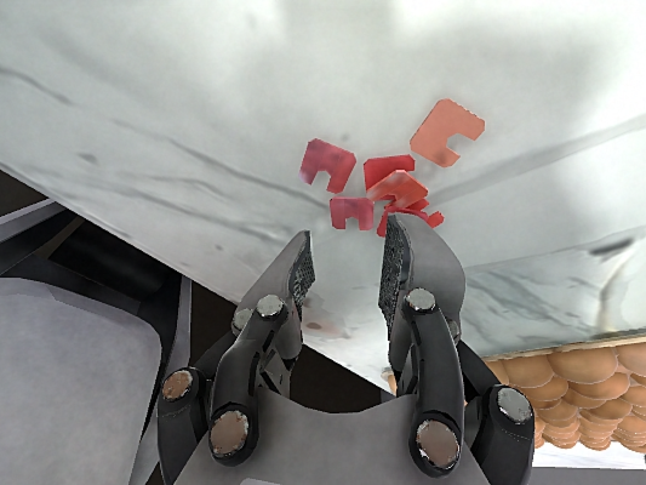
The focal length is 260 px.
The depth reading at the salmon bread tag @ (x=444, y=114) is 99 mm.
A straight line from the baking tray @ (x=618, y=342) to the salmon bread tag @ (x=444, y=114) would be 246 mm long.
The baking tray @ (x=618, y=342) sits 192 mm from the camera.
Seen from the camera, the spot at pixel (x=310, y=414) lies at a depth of 62 mm.
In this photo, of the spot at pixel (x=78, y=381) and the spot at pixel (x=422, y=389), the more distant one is the spot at pixel (x=78, y=381).
